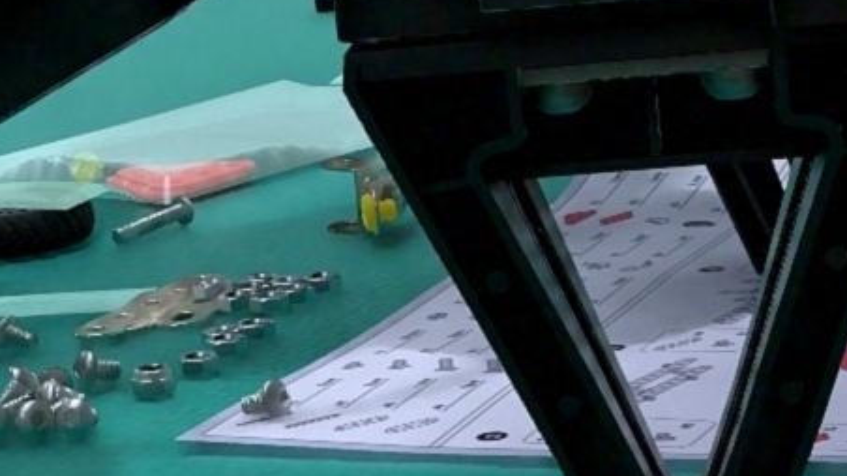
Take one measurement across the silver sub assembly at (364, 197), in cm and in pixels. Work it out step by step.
Actual span ~ 1.6 cm
Opposite edges: (364, 157), (364, 231)
Span in the image = 231 - 157 = 74 px
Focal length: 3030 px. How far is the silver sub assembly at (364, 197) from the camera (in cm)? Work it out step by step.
Depth = focal length * actual span / span in the image = 3030 * 1.6 / 74 = 65.5 cm
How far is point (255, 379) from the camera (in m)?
0.522
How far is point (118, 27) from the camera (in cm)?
35.7
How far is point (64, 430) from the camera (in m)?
0.494
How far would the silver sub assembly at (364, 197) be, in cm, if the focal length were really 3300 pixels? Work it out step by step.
Depth = focal length * actual span / span in the image = 3300 * 1.6 / 74 = 71.4 cm
